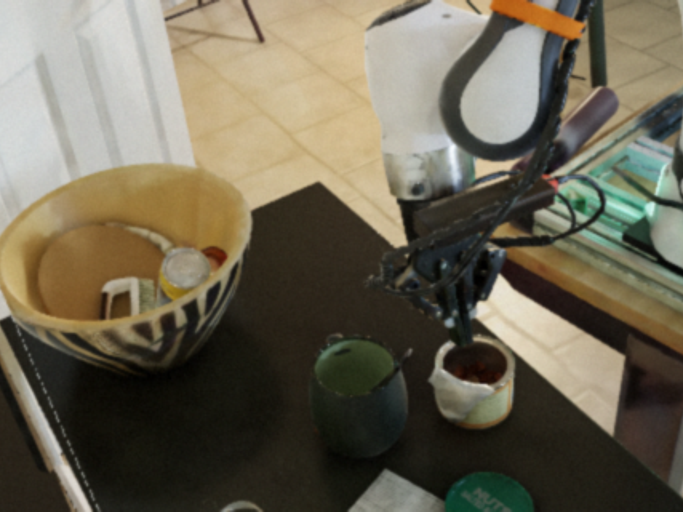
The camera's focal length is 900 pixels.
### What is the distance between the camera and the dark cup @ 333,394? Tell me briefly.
Along the camera's viewing axis, the dark cup @ 333,394 is 35.4 inches out.

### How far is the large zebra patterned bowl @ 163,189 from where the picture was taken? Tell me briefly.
In camera coordinates, the large zebra patterned bowl @ 163,189 has a depth of 46.4 inches.

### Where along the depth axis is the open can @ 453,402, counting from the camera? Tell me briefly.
The open can @ 453,402 lies at roughly 37.8 inches from the camera.

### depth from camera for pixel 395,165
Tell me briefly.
The range from the camera to pixel 395,165 is 34.3 inches.

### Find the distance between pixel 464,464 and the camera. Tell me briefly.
The camera is separated from pixel 464,464 by 37.6 inches.

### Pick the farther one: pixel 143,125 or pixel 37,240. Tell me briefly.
Between pixel 143,125 and pixel 37,240, the more distant from the lens is pixel 143,125.

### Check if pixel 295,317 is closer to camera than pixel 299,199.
Yep

